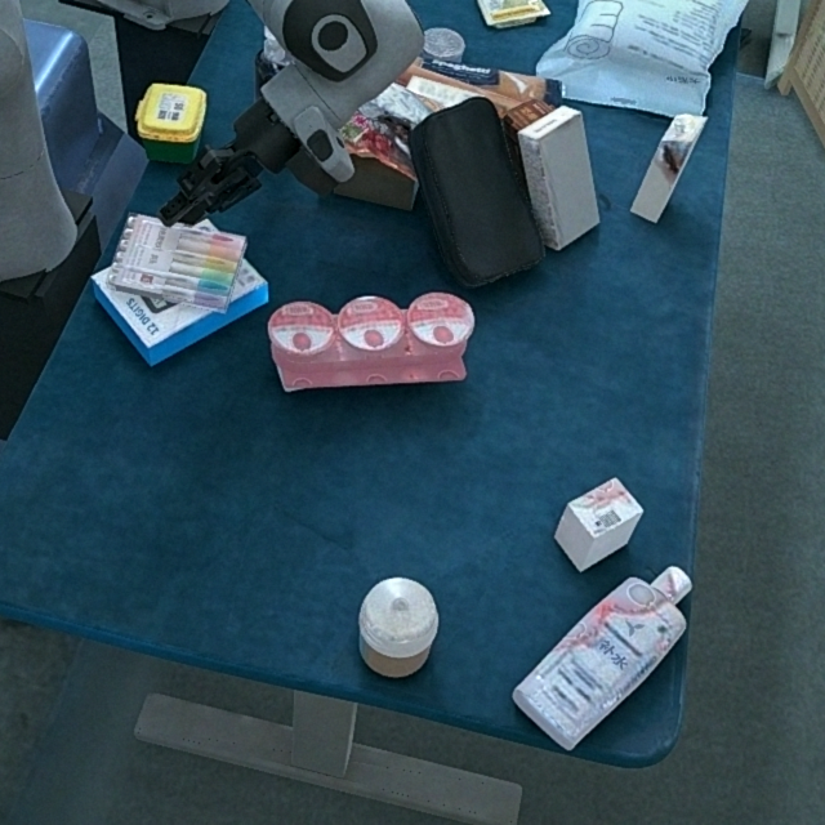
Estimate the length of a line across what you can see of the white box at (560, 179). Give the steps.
Real size ≈ 15.6 cm
Endpoints: (548, 114), (573, 240)
Apparent size = √((573 − 548)² + (240 − 114)²) = 128 px
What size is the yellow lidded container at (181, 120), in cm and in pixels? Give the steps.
Real size ≈ 9.4 cm
Endpoints: (165, 160), (173, 85)
Apparent size = √((173 − 165)² + (160 − 85)²) = 75 px
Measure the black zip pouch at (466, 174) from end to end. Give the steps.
Real size ≈ 20.6 cm
Endpoints: (443, 108), (502, 276)
Apparent size = √((502 − 443)² + (276 − 108)²) = 178 px
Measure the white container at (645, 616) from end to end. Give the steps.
Real size ≈ 18.0 cm
Endpoints: (537, 724), (665, 596)
Apparent size = √((665 − 537)² + (724 − 596)²) = 181 px
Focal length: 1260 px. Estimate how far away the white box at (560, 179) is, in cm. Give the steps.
Distance = focal length × real size ÷ apparent size = 1260 × 15.6 ÷ 128 = 153.6 cm
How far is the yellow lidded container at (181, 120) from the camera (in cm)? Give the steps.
Distance = focal length × real size ÷ apparent size = 1260 × 9.4 ÷ 75 = 157.9 cm
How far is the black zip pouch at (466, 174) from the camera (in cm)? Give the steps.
Distance = focal length × real size ÷ apparent size = 1260 × 20.6 ÷ 178 = 145.8 cm
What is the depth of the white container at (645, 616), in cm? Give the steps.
Distance = focal length × real size ÷ apparent size = 1260 × 18.0 ÷ 181 = 125.3 cm
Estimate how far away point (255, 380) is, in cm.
137.3
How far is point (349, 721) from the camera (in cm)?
167.1
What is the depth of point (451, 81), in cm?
161.9
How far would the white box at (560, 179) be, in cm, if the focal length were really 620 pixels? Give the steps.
Distance = focal length × real size ÷ apparent size = 620 × 15.6 ÷ 128 = 75.6 cm
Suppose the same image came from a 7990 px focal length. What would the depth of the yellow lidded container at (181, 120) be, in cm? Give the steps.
Distance = focal length × real size ÷ apparent size = 7990 × 9.4 ÷ 75 = 1001.4 cm
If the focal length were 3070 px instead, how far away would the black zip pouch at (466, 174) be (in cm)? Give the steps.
Distance = focal length × real size ÷ apparent size = 3070 × 20.6 ÷ 178 = 355.3 cm
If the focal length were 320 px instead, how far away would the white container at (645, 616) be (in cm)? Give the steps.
Distance = focal length × real size ÷ apparent size = 320 × 18.0 ÷ 181 = 31.8 cm
